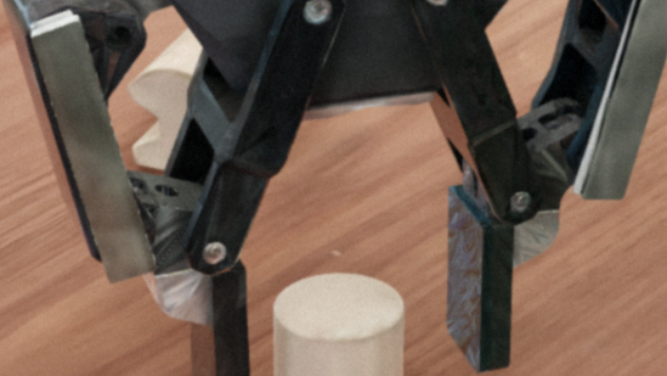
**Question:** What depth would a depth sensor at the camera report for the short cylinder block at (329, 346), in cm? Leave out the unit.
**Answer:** 57.1

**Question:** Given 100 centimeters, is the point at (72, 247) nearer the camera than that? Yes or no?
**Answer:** yes

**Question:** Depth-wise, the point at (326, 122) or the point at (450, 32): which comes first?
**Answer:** point at (450, 32)

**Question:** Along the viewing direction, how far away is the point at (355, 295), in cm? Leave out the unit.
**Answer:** 58.6

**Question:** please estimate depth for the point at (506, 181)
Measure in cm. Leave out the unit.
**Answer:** 55.9

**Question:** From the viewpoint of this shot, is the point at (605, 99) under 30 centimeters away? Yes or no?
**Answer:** no

